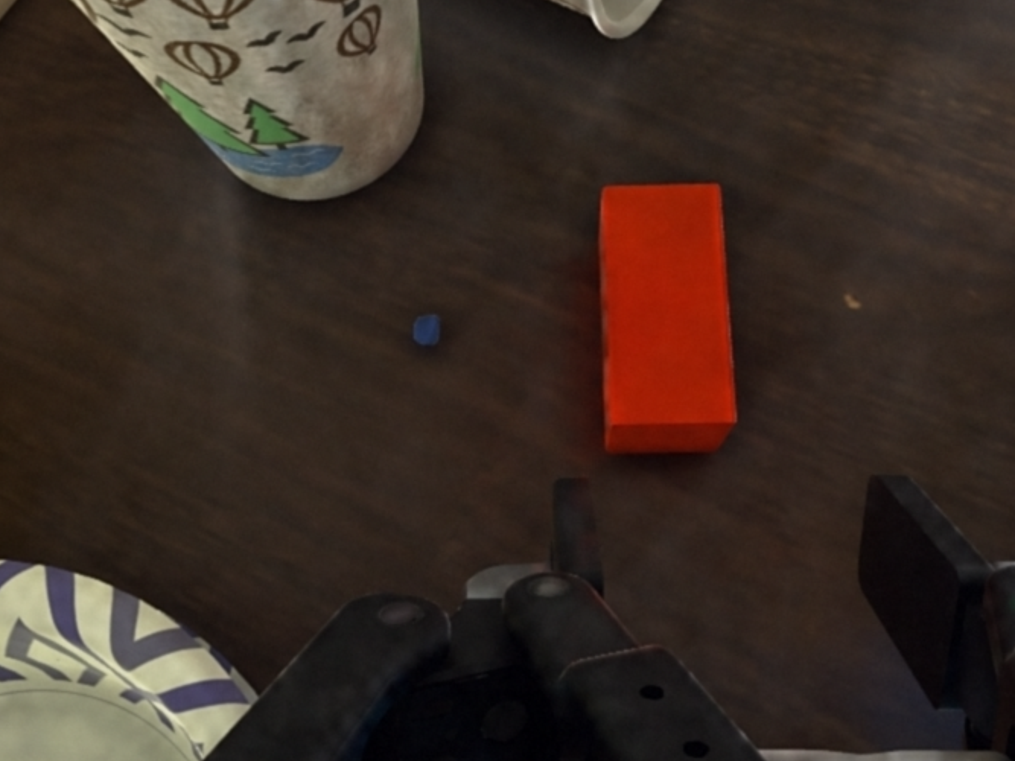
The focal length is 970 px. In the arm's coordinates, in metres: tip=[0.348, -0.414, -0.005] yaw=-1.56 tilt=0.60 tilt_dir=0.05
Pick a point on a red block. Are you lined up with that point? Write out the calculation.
Red block: pixel (653, 309)
Where the gripper would land if lowered vertically: (679, 563)
Gap right in the image ≈ -0.007 m
Gap up in the image ≈ 0.054 m
Image right, in the arm's axes = (cos(yaw), sin(yaw)) = (cos(-1.56), sin(-1.56)) = (0.011, -1.000)
Image up, in the arm's axes = (-sin(yaw), cos(yaw)) = (1.000, 0.011)
Move = gap right · image right + gap up · image up = -0.007 · (0.011, -1.000) + 0.054 · (1.000, 0.011) = (0.054, 0.008) m
New position = tip + move = (0.348, -0.414) + (0.054, 0.008) = (0.402, -0.406) m
Length of the move = √(0.054² + 0.008²) = 0.055 m
Lined up (within 0.02 m)? 0.055 ≥ 0.02, so no
